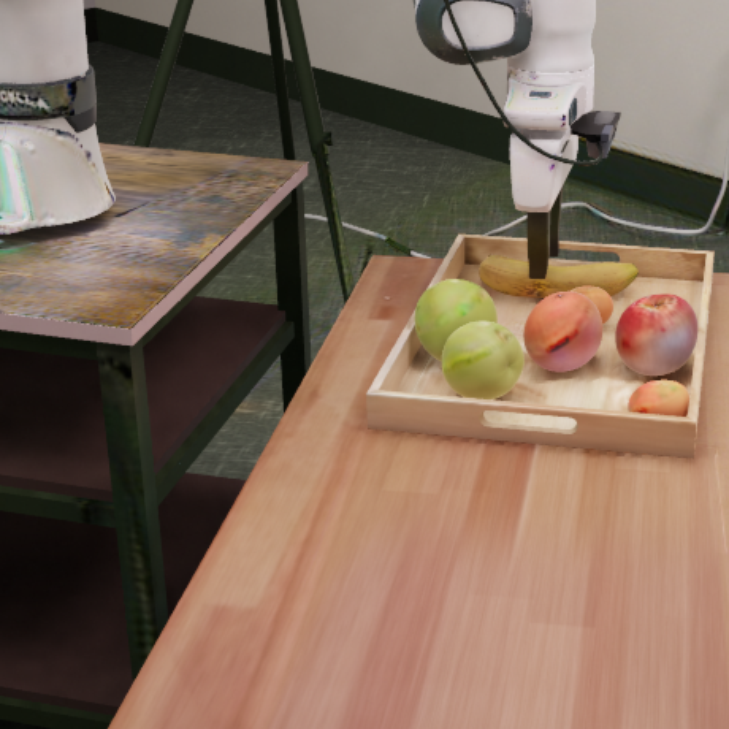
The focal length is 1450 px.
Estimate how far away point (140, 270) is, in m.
1.369
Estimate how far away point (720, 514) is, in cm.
116.1
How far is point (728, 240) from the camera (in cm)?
312.8
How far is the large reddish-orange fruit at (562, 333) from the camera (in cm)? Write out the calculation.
Actual span ≈ 7.6 cm
Endpoints: (562, 291), (562, 372)
Apparent span = 372 - 291 = 81 px
Depth = focal length * actual span / apparent span = 1450 * 7.6 / 81 = 136.0 cm
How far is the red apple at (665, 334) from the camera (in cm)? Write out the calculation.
Actual span ≈ 7.7 cm
Endpoints: (615, 334), (697, 334)
Apparent span = 697 - 615 = 82 px
Depth = focal length * actual span / apparent span = 1450 * 7.7 / 82 = 136.2 cm
